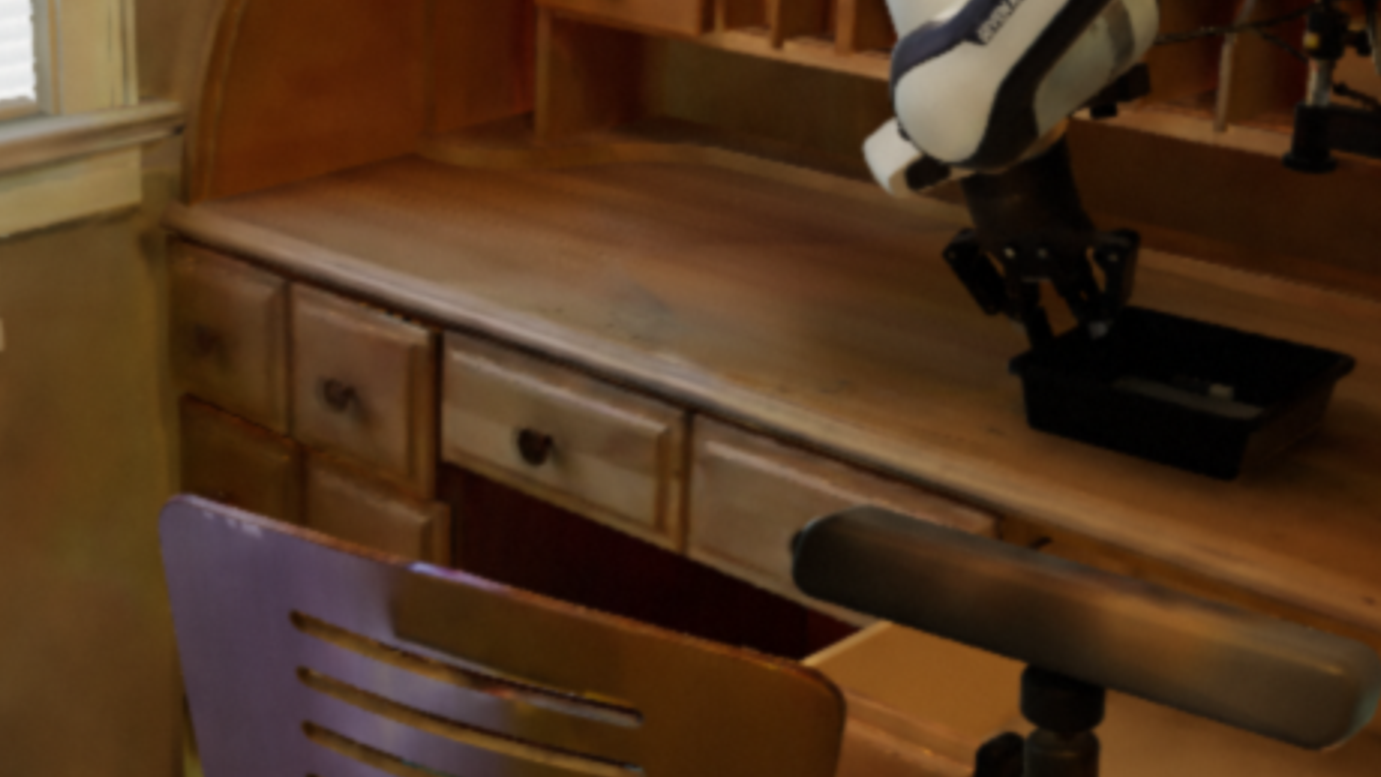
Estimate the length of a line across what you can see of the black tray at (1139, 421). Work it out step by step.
Real span ~ 20.2 cm
Edges: (1018, 355), (1317, 424)
Span in the image = sqrt((1317 - 1018)**2 + (424 - 355)**2) = 307 px
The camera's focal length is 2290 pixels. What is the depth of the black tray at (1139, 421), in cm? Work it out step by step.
Distance = focal length * real span / span in the image = 2290 * 20.2 / 307 = 150.7 cm
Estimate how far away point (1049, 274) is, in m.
1.544
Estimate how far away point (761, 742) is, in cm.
117.4
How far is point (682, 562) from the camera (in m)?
2.170
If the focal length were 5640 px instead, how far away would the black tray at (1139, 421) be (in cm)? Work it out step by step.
Distance = focal length * real span / span in the image = 5640 * 20.2 / 307 = 371.1 cm
